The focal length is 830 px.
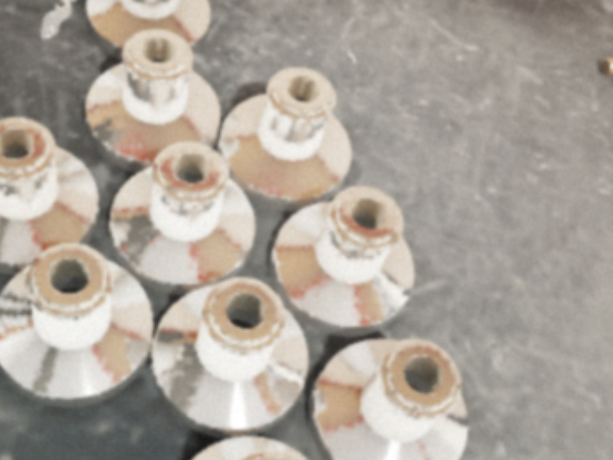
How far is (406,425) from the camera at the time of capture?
0.891 feet

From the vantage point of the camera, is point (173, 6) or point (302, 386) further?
point (173, 6)

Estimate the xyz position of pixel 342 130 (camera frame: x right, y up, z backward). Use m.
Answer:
(0.015, 0.043, -0.359)

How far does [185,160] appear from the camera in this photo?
298 millimetres

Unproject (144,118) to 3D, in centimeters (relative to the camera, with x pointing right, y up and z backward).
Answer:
(-6.5, 4.5, -33.1)

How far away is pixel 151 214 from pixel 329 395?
3.66 inches

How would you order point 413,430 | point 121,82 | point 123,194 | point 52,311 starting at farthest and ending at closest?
point 121,82
point 123,194
point 413,430
point 52,311

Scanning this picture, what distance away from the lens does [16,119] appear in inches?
11.30

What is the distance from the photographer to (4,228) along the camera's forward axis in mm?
297

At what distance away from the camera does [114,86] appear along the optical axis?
34.2cm

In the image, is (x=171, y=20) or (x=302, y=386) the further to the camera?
(x=171, y=20)

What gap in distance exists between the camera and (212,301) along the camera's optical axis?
0.874 ft

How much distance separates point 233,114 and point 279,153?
0.103 ft

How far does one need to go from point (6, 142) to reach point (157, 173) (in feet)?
0.179

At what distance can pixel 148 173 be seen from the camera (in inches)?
12.86

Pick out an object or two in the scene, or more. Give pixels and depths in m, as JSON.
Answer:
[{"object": "chrome fitting", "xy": [38, 324], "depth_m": 0.270}]

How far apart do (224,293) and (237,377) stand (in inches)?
1.25

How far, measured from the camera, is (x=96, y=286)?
0.854ft
